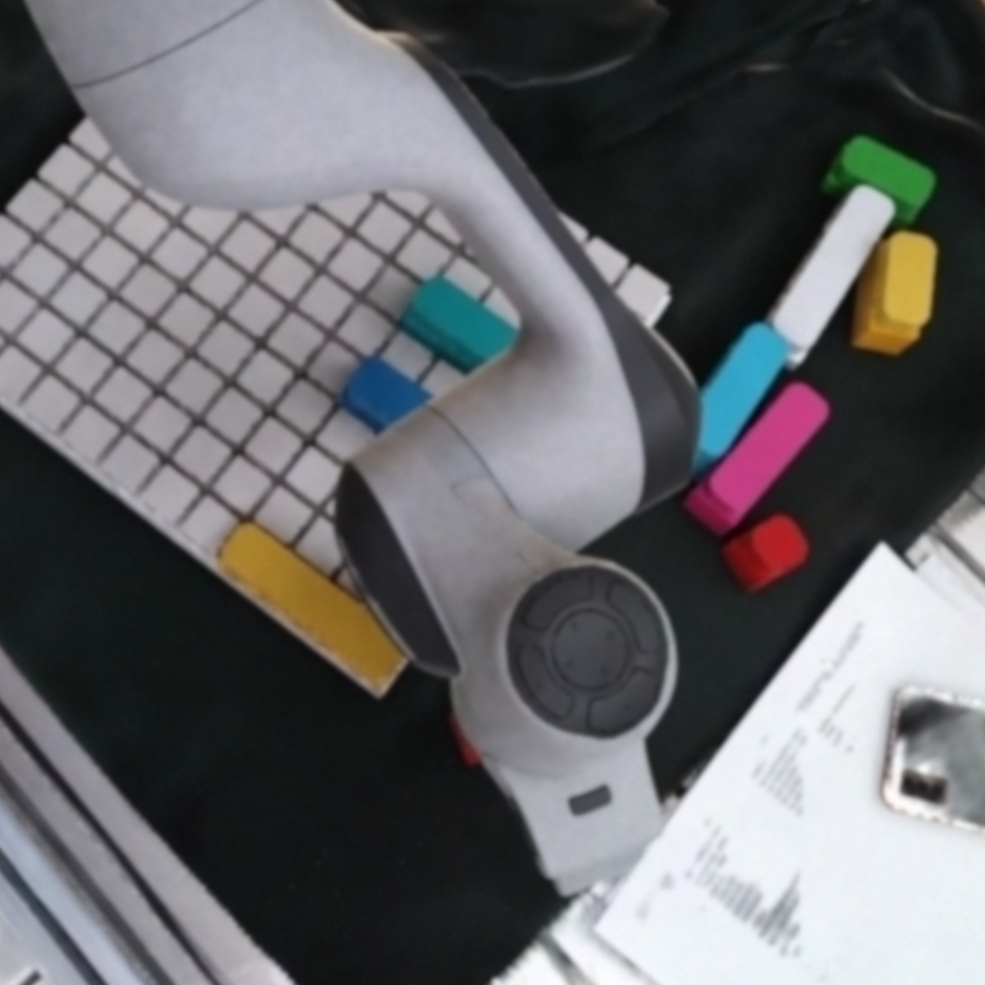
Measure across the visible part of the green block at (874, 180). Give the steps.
True span: about 6.6 cm
Endpoints: (834, 160), (922, 204)
Apparent span = sqrt((922 - 834)^2 + (204 - 160)^2) = 98 px
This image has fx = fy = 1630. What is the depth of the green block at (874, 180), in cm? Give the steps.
Distance from the camera = focal length * true span / apparent span = 1630 * 6.6 / 98 = 109.8 cm
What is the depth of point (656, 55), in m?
1.12
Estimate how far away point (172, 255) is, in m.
1.06
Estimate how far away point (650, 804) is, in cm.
79.0
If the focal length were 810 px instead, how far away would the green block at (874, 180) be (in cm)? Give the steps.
Distance from the camera = focal length * true span / apparent span = 810 * 6.6 / 98 = 54.6 cm
